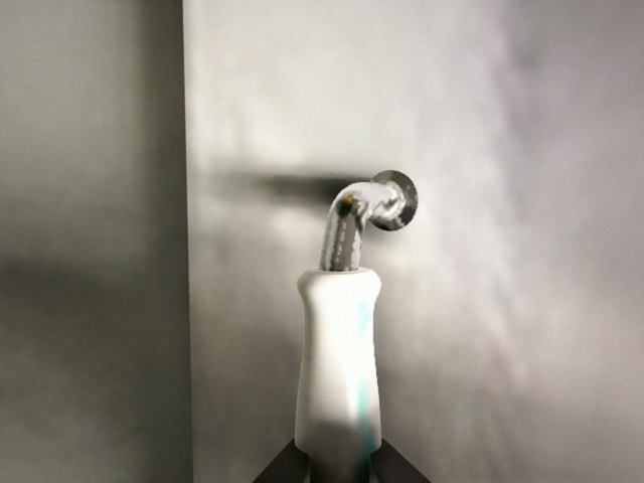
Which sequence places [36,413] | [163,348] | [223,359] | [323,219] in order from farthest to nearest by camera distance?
1. [36,413]
2. [163,348]
3. [223,359]
4. [323,219]

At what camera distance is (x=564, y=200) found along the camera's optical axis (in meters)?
0.113

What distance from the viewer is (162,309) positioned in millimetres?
213

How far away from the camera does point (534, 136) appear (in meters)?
0.115

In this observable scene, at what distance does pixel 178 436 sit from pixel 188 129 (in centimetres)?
11.7

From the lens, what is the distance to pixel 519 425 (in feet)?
0.394

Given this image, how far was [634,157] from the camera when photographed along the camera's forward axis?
0.106 metres

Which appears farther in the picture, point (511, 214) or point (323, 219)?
point (323, 219)

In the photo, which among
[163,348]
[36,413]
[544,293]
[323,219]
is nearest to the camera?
[544,293]

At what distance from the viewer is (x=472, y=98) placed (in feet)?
0.398

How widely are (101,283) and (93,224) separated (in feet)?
0.080

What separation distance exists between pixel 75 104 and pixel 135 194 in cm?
5.2

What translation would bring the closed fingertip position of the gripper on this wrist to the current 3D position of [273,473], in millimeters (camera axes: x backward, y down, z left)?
(20, -4, 13)

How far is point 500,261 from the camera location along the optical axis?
120mm

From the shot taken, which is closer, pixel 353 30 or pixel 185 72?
pixel 353 30

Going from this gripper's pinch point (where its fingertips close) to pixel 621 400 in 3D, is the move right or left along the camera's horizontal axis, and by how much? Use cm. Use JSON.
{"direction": "right", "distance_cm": 5.3}

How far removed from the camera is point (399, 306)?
0.133 m

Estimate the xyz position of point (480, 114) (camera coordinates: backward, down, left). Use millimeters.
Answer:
(-121, -27, -34)

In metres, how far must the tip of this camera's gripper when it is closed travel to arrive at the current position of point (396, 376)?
0.023

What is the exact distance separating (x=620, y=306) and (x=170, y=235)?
0.498 feet

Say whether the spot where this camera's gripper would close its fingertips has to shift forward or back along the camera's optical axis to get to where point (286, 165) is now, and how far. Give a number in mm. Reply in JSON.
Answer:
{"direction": "forward", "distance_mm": 27}

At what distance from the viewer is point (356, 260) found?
0.112m

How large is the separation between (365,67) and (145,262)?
0.124m

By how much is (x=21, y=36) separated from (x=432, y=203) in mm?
219

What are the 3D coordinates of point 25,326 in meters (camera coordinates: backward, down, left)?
(-0.265, 0.040, 0.139)

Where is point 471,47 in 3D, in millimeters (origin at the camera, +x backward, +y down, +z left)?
(-121, -41, -32)
